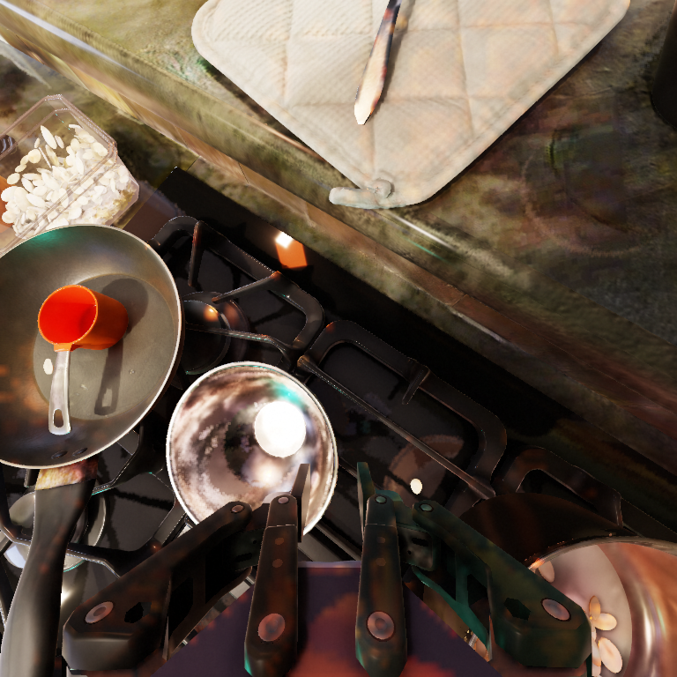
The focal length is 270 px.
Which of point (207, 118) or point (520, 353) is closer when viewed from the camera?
point (207, 118)

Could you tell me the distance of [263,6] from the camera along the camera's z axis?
6.68 inches

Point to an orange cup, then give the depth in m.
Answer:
[62,313], 0.246 m

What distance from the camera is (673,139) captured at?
0.15 meters

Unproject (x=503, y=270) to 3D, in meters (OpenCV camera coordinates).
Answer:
(0.085, -0.035, 0.141)

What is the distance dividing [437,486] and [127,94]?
42.6 cm

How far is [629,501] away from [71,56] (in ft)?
2.00

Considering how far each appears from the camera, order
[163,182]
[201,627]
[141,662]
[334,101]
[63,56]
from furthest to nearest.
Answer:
[163,182], [201,627], [63,56], [334,101], [141,662]

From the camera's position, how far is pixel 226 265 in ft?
1.09

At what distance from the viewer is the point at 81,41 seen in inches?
7.53

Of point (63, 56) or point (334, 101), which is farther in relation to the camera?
point (63, 56)

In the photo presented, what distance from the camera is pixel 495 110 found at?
0.14 meters

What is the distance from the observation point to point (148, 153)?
1.226 ft

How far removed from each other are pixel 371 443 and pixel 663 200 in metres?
0.27

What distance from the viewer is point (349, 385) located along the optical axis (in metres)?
0.30

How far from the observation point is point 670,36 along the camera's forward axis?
5.03 inches

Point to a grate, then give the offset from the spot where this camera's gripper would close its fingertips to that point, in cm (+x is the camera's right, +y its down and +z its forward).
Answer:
(480, 488), offset (11.8, 3.6, 5.5)

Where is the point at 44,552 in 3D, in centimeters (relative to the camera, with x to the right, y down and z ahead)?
(-20.0, 14.5, 18.5)

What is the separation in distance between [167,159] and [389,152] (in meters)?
0.38
